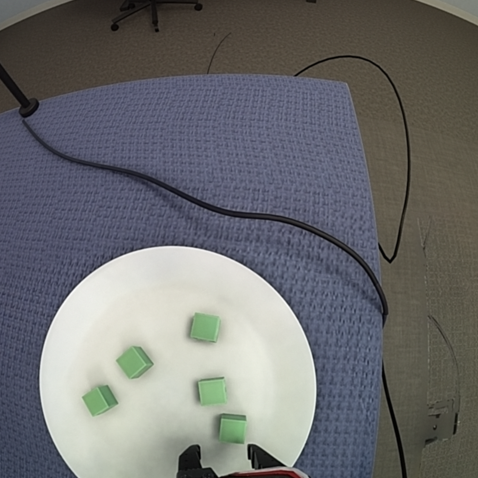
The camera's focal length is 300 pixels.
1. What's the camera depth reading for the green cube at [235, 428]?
0.213m
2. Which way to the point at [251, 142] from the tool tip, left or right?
Right
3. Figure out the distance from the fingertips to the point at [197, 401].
0.056m
